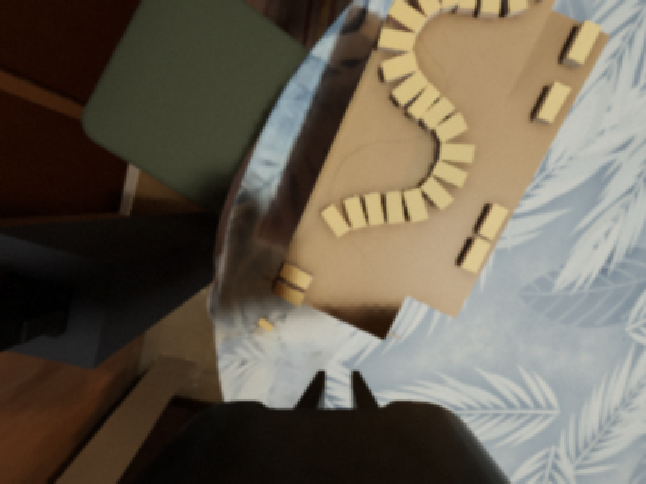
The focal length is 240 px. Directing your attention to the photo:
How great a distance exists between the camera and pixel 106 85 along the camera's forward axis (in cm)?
55.8

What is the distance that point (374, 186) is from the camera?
14.8 centimetres

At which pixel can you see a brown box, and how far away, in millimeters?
(525, 52), 127 millimeters

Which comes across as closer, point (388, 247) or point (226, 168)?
point (388, 247)

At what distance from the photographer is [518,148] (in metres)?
0.132

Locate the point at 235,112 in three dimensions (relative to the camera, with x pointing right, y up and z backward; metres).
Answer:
(-0.187, 0.285, -0.560)

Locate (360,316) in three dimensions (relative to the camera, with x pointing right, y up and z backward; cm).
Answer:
(2.6, -4.9, -15.8)

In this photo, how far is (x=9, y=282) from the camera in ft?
0.999

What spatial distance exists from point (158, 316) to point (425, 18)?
1.725ft

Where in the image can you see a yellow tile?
(394,65)

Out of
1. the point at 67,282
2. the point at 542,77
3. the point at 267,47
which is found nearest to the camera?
the point at 542,77

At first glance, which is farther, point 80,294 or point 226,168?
point 226,168

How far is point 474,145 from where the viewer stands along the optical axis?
131 mm

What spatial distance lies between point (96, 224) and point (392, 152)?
0.485 metres

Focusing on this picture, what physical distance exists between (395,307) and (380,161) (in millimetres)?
92

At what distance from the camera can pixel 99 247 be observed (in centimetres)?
34.5

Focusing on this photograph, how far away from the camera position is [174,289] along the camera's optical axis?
47.5cm

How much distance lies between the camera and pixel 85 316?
32.2 centimetres

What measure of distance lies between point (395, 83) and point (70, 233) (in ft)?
1.458
